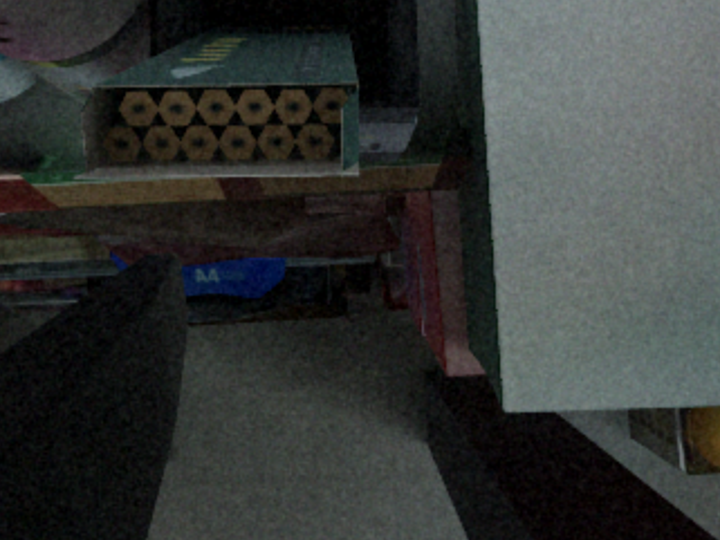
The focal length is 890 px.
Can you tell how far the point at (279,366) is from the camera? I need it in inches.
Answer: 66.7 inches
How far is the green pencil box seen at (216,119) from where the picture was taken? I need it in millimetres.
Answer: 164 millimetres
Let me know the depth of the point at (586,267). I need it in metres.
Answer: 0.292 metres
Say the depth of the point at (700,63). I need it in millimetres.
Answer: 289 millimetres
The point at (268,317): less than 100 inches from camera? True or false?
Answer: True
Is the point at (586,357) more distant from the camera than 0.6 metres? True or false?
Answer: False
